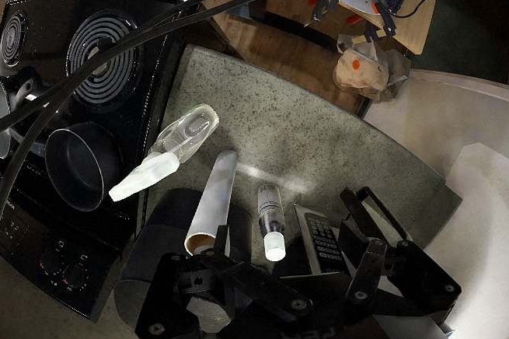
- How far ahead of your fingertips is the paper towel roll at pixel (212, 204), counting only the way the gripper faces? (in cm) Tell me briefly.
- Looks like 11.2 cm.
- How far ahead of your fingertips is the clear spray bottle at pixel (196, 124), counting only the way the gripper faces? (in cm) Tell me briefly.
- Looks like 17.4 cm.
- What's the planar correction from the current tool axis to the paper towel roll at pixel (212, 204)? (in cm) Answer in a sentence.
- Move the gripper 7.4 cm left and 1.8 cm down.
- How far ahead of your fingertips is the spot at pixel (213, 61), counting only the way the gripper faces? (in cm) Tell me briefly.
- Looks like 27.6 cm.
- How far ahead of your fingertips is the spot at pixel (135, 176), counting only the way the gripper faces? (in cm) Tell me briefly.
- Looks like 5.7 cm.
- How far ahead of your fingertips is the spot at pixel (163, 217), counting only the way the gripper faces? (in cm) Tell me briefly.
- Looks like 22.9 cm.
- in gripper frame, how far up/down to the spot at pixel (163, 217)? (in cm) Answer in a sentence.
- The up/down move of the end effector in its own frame that lines it up with the spot at pixel (163, 217) is 8.6 cm down.
